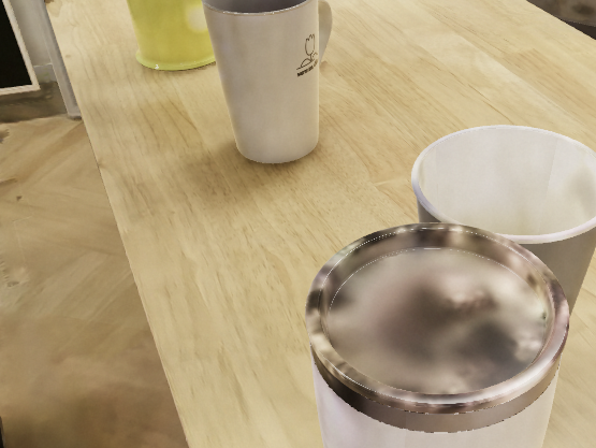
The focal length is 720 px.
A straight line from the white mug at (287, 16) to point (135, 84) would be 25.9 cm long.
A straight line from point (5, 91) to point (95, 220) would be 55.8 cm long.
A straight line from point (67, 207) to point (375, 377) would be 166.7 cm long.
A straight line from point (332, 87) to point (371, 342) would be 49.8 cm long.
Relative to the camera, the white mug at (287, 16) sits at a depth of 51.2 cm.
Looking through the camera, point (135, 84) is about 72.5 cm away.
